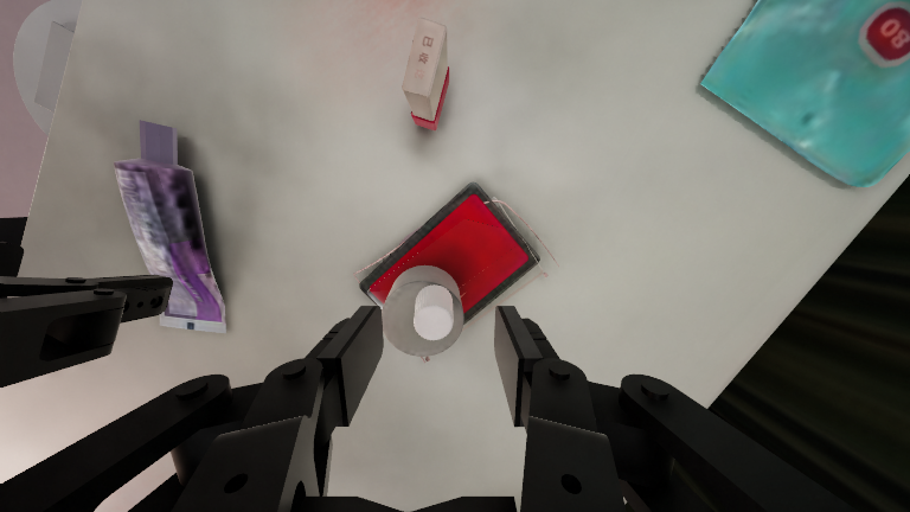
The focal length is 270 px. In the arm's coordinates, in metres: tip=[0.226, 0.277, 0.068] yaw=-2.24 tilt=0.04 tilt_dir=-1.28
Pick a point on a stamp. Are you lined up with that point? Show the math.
Stamp: at (425, 103)
Going straight down, the gripper lands at: (443, 266)
Gap right in the image ≈ -0.008 m
Gap up in the image ≈ 0.102 m
Image right, in the arm's axes = (cos(yaw), sin(yaw)) = (cos(-2.24), sin(-2.24)) = (-0.620, -0.784)
Image up, in the arm's axes = (-sin(yaw), cos(yaw)) = (0.784, -0.620)
Move = gap right * image right + gap up * image up = -0.008 * (-0.620, -0.784) + 0.102 * (0.784, -0.620) = (0.085, -0.057) m
Target = tip + move = (0.226, 0.277) + (0.085, -0.057) = (0.311, 0.220) m
Length of the move = sqrt(0.085^2 + (-0.057)^2) = 0.102 m
Lined up (within 0.02 m)? 0.102 >= 0.02, so no
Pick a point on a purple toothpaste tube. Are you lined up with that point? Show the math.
Purple toothpaste tube: at (166, 244)
Going straight down, the gripper lands at: (443, 266)
Gap right in the image ≈ -0.194 m
Gap up in the image ≈ 0.018 m
Image right, in the arm's axes = (cos(yaw), sin(yaw)) = (cos(-2.24), sin(-2.24)) = (-0.620, -0.784)
Image up, in the arm's axes = (-sin(yaw), cos(yaw)) = (0.784, -0.620)
Move = gap right * image right + gap up * image up = -0.194 * (-0.620, -0.784) + 0.018 * (0.784, -0.620) = (0.134, 0.141) m
Target = tip + move = (0.226, 0.277) + (0.134, 0.141) = (0.360, 0.418) m
Length of the move = sqrt(0.134^2 + 0.141^2) = 0.195 m
Lined up (within 0.02 m)? 0.195 >= 0.02, so no
